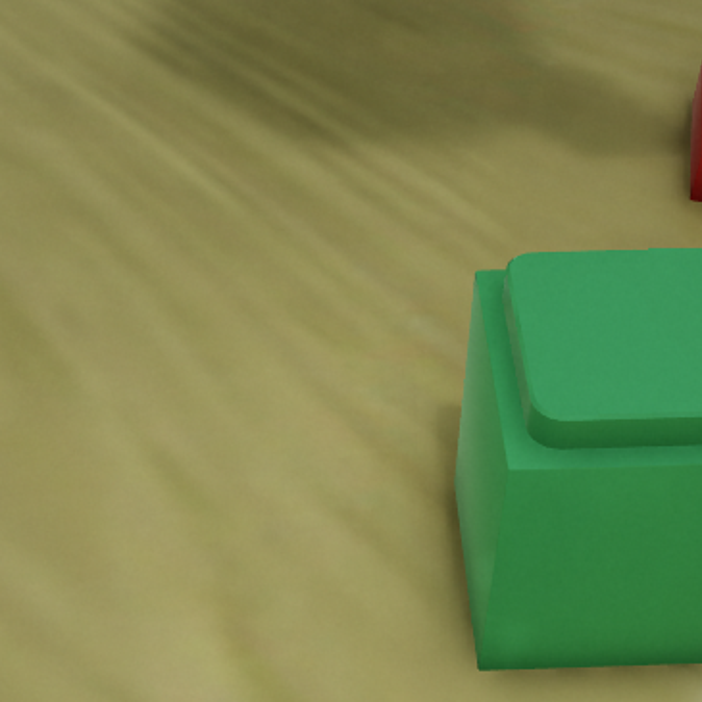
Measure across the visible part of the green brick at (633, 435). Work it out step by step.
Physical size ≈ 5.1 cm
Edge pixels: (627, 250), (641, 665)
Size in the image = sqrt((641 - 627)^2 + (665 - 250)^2) = 415 px
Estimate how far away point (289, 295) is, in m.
0.20
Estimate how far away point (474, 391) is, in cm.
14.9
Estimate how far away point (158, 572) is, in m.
0.17
